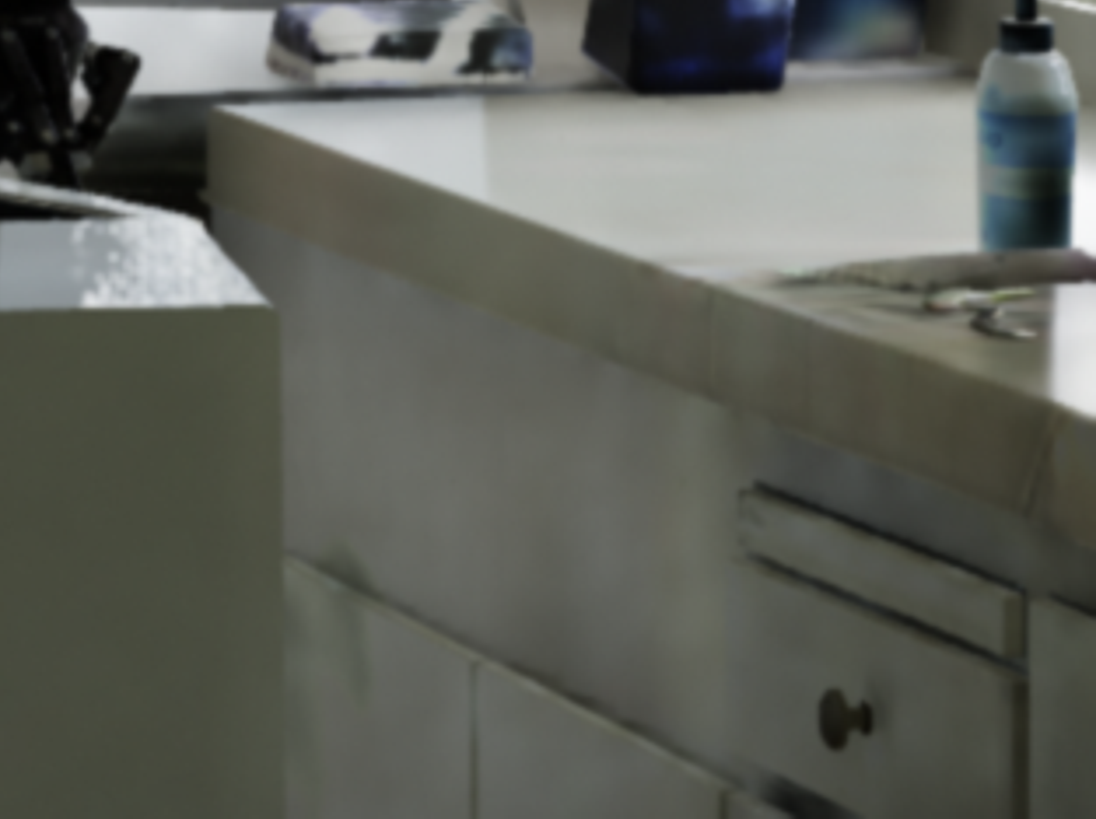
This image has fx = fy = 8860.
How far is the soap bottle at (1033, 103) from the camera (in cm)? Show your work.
Real span ≈ 5.8 cm
Opposite edges: (974, 103), (1078, 103)
Span in the image = 1078 - 974 = 104 px
Depth = focal length * real span / span in the image = 8860 * 5.8 / 104 = 494.1 cm
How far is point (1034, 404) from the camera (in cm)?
439.9
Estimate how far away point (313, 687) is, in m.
5.61
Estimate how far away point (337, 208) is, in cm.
552.6
